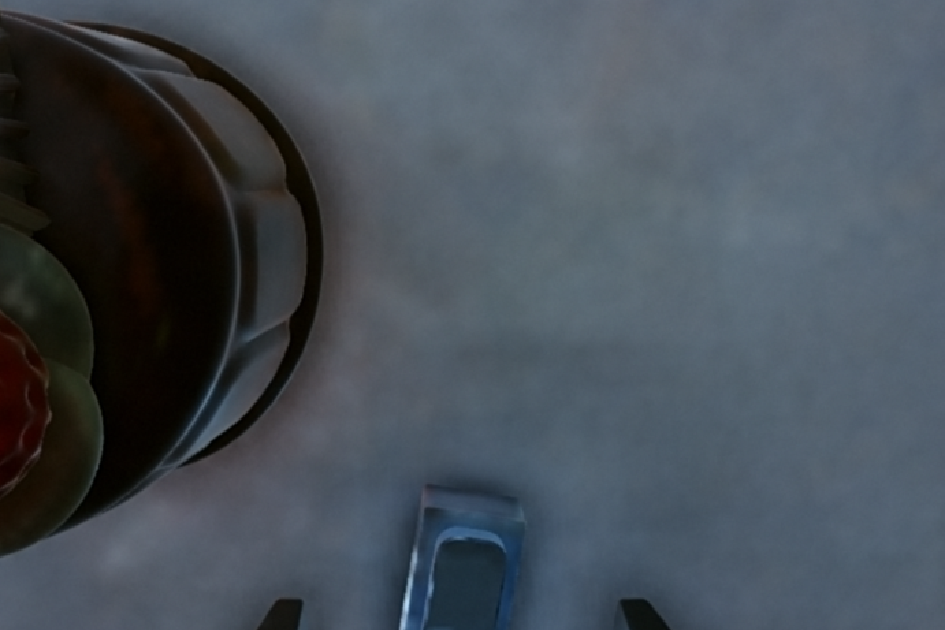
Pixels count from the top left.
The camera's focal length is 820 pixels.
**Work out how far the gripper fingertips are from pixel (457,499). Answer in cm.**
Something like 1.8 cm.

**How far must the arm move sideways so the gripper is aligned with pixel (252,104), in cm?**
Best guess: 2.8 cm left.

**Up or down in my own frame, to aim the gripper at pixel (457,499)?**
Shift up.

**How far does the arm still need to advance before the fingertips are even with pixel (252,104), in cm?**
Roughly 2.5 cm ahead of the tips.

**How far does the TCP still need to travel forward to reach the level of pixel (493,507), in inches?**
It's 0.5 in.

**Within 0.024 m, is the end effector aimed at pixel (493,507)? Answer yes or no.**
yes

